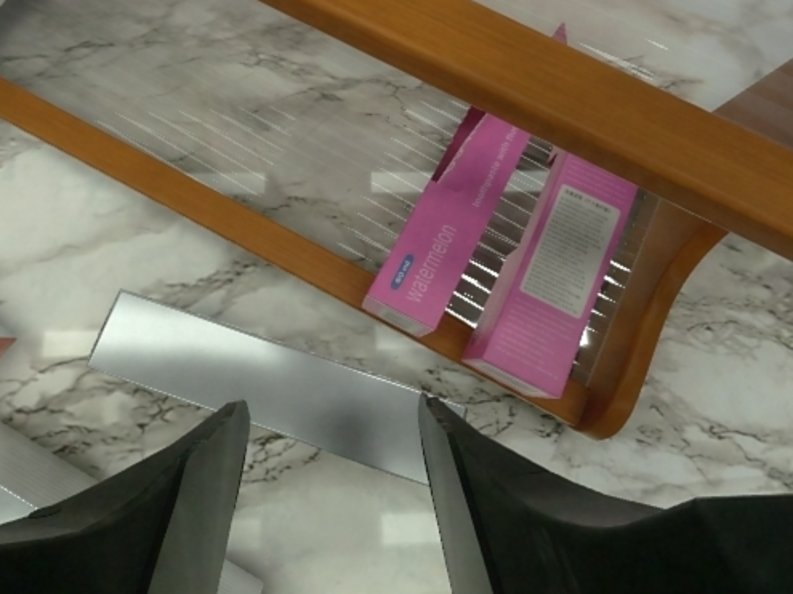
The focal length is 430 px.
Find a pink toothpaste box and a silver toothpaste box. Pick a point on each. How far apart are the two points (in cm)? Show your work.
Pink toothpaste box: at (559, 308), depth: about 19.3 cm
Silver toothpaste box: at (311, 397), depth: about 19.4 cm
Offset across the image: about 11.7 cm
Depth offset = 19.4 - 19.3 = 0.1 cm
Straight-line distance = sqrt(offset across the image^2 + depth offset^2) = sqrt(11.7^2 + 0.1^2) = 11.7 cm
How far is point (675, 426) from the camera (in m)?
0.24
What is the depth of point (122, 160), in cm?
23.5
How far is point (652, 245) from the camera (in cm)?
23.1
